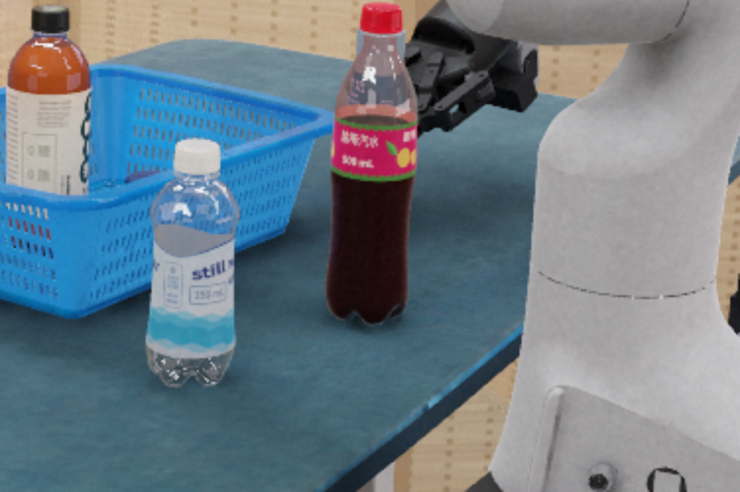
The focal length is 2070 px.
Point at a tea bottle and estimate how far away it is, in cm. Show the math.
Location: (63, 109)
Endpoints: (6, 109), (90, 113)
Size in pixels = √((90 - 6)² + (113 - 109)²) = 84 px
Actual size ≈ 6.6 cm
Depth = focal length × actual size / size in pixels = 2070 × 6.6 / 84 = 162.6 cm
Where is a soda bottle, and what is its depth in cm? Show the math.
Location: (355, 286)
Endpoints: (366, 324), (379, 33)
Size in pixels = √((379 - 366)² + (324 - 33)²) = 291 px
Actual size ≈ 21.8 cm
Depth = focal length × actual size / size in pixels = 2070 × 21.8 / 291 = 155.1 cm
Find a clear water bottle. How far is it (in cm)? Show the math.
Location: (201, 233)
Endpoints: (189, 377), (196, 175)
Size in pixels = √((196 - 189)² + (377 - 175)²) = 202 px
Actual size ≈ 13.9 cm
Depth = focal length × actual size / size in pixels = 2070 × 13.9 / 202 = 142.4 cm
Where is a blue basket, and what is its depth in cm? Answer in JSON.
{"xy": [126, 252], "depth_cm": 154.6}
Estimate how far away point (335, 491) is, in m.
1.30
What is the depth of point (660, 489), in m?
1.18
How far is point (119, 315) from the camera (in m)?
1.54
